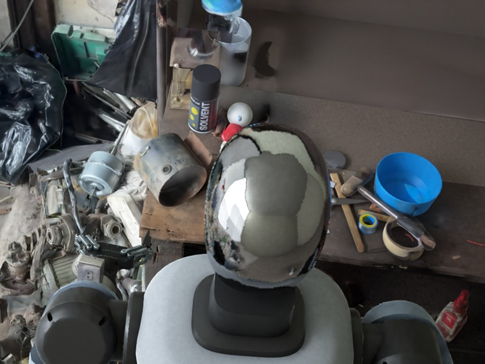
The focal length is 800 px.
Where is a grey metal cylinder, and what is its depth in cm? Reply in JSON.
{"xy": [175, 158], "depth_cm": 166.8}
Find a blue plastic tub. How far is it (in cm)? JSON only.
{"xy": [397, 175], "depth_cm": 185.8}
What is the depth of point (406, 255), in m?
1.71
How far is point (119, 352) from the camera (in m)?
1.01
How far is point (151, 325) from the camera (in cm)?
96.7
